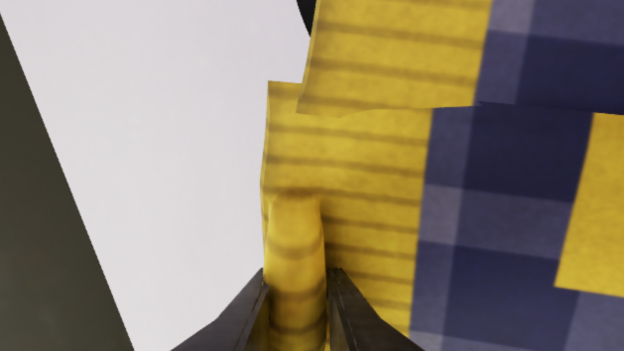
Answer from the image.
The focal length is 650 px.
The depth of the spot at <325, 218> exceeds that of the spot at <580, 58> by 2 centimeters.
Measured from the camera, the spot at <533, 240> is 13 centimeters away.
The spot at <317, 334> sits 13 centimeters from the camera.
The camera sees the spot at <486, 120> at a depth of 12 centimeters.
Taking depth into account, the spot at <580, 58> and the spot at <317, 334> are 7 centimeters apart.
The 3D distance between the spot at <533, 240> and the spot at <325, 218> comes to 4 centimeters.
